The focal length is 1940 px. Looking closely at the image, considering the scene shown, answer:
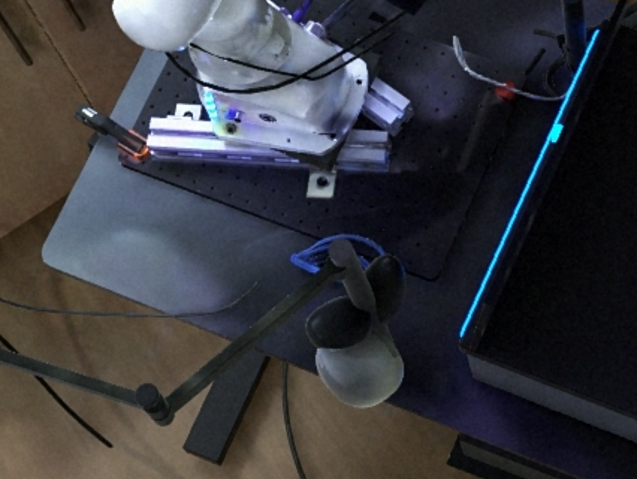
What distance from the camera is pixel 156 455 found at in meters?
3.152

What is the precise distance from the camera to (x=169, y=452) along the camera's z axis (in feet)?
10.334

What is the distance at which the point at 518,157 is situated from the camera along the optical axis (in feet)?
8.086

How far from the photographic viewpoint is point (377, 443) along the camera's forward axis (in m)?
3.100

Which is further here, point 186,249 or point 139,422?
point 139,422

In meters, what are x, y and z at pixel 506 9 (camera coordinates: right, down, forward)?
(0.245, -0.300, 2.543)

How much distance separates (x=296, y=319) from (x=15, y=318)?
976mm

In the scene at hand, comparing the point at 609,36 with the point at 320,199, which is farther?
the point at 320,199

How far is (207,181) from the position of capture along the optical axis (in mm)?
2507

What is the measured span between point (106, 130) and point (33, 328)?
2.690 feet

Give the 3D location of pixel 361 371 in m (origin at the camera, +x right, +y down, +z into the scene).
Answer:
(0.048, 0.148, 2.168)

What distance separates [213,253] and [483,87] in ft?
1.335

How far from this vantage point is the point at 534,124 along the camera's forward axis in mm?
2477

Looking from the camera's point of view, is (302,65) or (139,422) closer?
(302,65)

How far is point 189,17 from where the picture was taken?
6.953 feet

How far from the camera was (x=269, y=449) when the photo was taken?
10.252 feet
